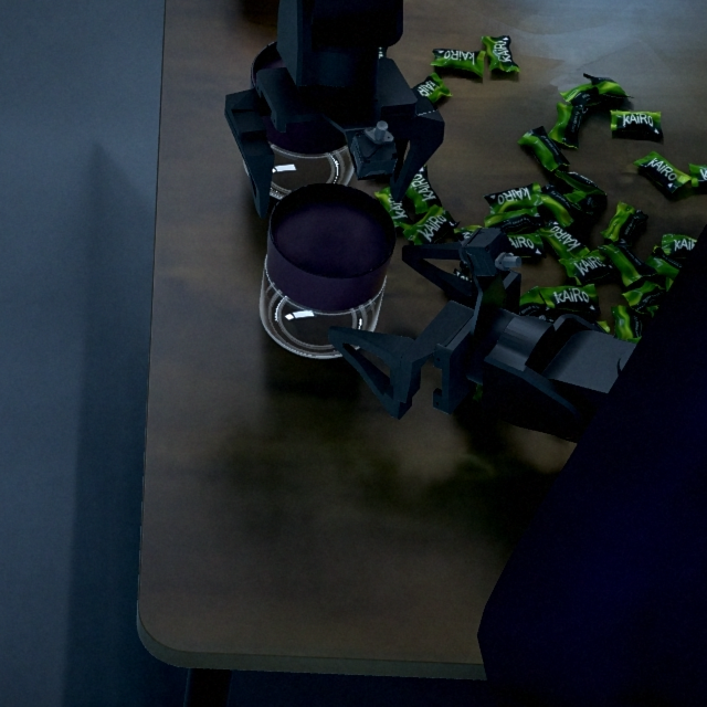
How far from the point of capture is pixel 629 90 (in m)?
2.01

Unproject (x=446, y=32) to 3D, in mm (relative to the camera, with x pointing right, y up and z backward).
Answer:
(80, 274, -2028)

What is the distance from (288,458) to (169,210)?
0.832ft

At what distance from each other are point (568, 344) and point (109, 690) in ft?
2.99

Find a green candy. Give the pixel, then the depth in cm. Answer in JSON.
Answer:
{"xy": [435, 228], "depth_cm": 186.6}

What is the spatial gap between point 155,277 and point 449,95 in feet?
1.07

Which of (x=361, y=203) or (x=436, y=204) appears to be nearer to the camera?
(x=361, y=203)

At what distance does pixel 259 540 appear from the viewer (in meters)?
1.67

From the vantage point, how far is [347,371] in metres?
1.78

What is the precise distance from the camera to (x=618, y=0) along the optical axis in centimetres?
208.3

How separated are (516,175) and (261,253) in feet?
0.76

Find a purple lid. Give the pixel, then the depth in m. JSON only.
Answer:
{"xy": [331, 254], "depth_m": 1.727}

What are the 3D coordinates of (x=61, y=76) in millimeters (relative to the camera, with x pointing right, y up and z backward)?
(-367, 348, -2984)

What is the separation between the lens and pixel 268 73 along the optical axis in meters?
1.68

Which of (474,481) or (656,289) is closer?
(474,481)

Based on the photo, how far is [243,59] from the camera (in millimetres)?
1976

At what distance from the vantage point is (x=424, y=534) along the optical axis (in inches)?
66.53

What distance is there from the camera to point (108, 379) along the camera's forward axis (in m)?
2.69

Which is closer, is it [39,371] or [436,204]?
[436,204]
